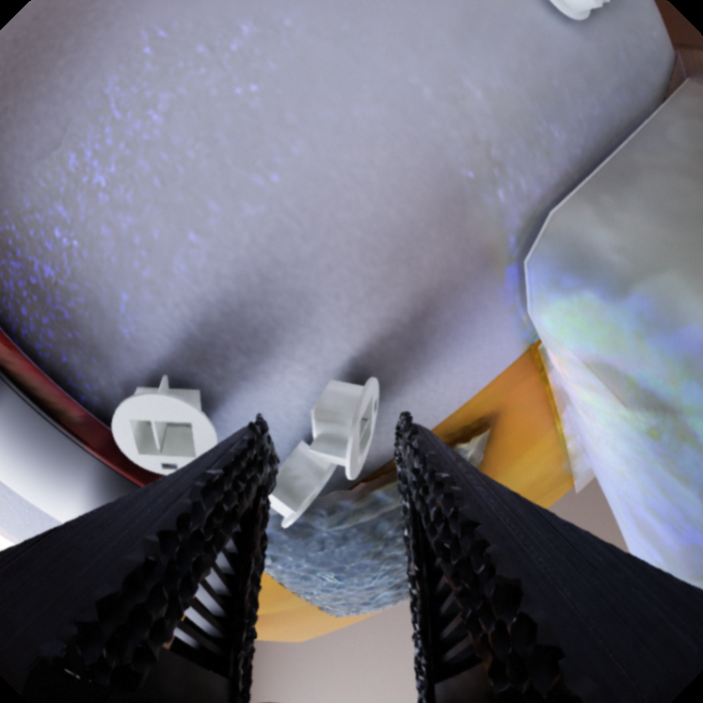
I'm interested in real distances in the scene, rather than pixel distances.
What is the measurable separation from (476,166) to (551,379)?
0.10m

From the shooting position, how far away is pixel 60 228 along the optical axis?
59mm

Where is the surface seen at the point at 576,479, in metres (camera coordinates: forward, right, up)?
(0.237, 0.208, -0.118)

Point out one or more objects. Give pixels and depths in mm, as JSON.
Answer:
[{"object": "white plastic holder", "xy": [351, 421], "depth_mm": 88}]

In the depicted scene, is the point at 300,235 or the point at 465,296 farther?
the point at 465,296

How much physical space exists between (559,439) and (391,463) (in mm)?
131

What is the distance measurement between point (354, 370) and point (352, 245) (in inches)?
1.61

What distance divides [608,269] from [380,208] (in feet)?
0.21

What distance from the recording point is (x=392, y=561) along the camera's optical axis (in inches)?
5.74

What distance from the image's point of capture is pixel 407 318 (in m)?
0.10

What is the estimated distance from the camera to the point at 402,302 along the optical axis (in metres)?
0.10

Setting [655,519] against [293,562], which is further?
[293,562]

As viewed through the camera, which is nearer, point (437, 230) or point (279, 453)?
point (437, 230)

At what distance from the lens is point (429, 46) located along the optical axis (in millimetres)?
61

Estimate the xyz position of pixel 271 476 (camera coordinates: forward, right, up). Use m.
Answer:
(0.077, -0.020, -0.032)

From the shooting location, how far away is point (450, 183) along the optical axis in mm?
84

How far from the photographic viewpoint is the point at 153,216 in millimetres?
67

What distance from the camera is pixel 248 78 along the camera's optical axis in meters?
0.06
